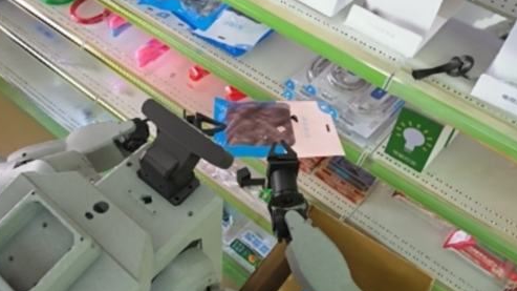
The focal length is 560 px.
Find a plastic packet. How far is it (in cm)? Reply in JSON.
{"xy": [316, 122], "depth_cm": 136.0}
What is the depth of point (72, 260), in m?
0.736
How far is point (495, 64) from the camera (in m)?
1.161
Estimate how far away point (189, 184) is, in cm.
93.7
